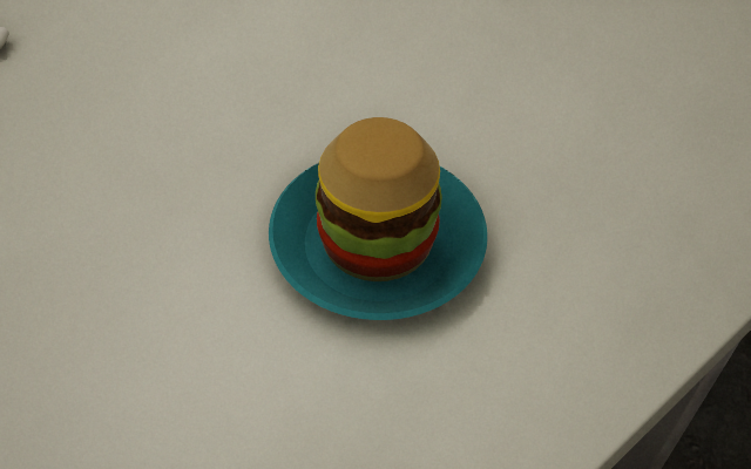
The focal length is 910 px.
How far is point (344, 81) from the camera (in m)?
0.478
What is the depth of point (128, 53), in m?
0.490
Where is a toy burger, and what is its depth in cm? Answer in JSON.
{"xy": [385, 229], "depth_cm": 36.3}
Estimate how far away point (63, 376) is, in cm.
36.5
